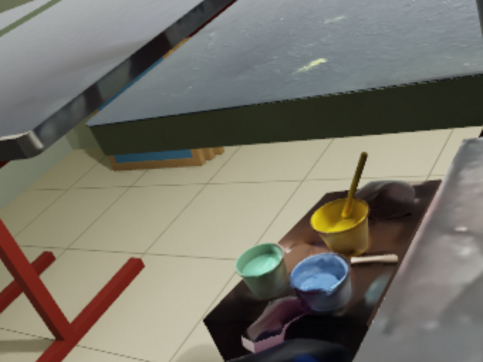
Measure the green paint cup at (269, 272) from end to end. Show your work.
Physical span ≈ 10.7 cm
Endpoints: (250, 248), (283, 290)
Span in the image = √((283 - 250)² + (290 - 248)²) = 53 px
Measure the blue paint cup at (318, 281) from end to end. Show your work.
Physical span ≈ 10.2 cm
Endpoints: (290, 281), (350, 281)
Span in the image = 350 - 290 = 60 px
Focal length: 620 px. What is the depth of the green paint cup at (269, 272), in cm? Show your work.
Depth = focal length · physical span / span in the image = 620 · 10.7 / 53 = 125.2 cm
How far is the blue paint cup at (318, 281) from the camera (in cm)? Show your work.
Depth = focal length · physical span / span in the image = 620 · 10.2 / 60 = 105.4 cm
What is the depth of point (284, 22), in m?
0.30
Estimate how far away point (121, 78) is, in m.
0.38
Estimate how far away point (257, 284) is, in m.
1.13
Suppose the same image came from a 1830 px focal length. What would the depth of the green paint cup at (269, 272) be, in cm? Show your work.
Depth = focal length · physical span / span in the image = 1830 · 10.7 / 53 = 369.5 cm
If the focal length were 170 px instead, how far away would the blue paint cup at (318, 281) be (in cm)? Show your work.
Depth = focal length · physical span / span in the image = 170 · 10.2 / 60 = 28.9 cm
